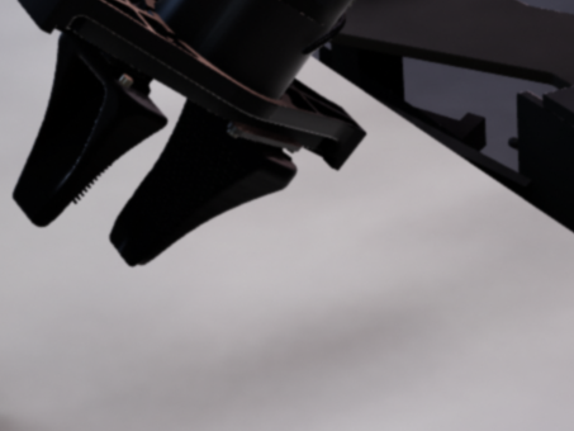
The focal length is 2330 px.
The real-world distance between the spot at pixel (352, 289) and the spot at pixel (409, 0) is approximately 0.37 m.
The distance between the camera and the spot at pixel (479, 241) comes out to 1.21 m.
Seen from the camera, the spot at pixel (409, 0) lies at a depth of 1.49 m.
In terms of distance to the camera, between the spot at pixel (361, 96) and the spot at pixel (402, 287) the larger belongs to the spot at pixel (361, 96).
